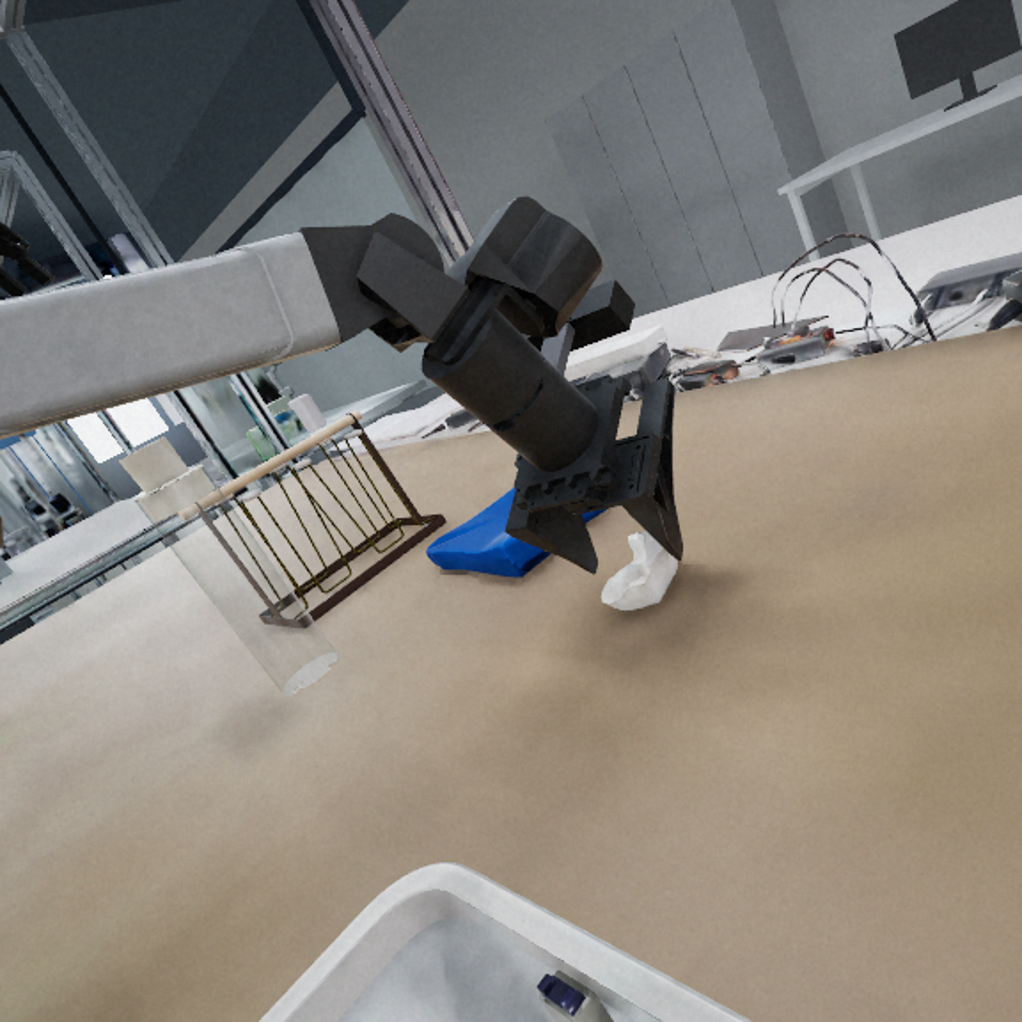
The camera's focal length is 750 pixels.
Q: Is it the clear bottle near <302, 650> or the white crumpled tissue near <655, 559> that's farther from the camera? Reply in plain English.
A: The farther one is the clear bottle.
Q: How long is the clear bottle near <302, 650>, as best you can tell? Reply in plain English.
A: Roughly 0.214 metres.
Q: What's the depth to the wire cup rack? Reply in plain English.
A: I'd say 1.005 metres.
